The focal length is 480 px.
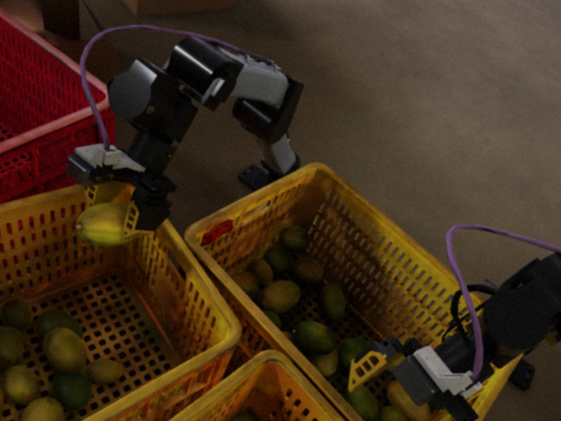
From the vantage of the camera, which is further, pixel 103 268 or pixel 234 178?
pixel 234 178

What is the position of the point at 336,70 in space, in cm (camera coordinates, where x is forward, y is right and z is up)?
(175.4, 20.6, 51.5)

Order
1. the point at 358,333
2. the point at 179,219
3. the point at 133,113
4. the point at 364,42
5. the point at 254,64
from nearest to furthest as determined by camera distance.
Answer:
the point at 133,113 → the point at 254,64 → the point at 358,333 → the point at 179,219 → the point at 364,42

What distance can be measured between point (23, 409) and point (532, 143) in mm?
1801

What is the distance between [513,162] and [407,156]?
433 millimetres

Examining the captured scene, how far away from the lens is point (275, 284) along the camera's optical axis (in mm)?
964

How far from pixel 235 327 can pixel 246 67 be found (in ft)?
1.195

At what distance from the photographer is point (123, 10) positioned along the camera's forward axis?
1634 mm

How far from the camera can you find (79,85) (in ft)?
2.849

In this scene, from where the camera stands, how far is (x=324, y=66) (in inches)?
68.99

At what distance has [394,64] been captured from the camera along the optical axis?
1923 mm

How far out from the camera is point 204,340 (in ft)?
2.433

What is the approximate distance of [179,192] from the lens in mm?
1138

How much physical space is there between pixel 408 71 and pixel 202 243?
1436 millimetres

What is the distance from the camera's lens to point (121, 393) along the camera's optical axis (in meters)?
0.790

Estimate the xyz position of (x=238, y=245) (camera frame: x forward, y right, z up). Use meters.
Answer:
(0.913, -0.082, -0.068)
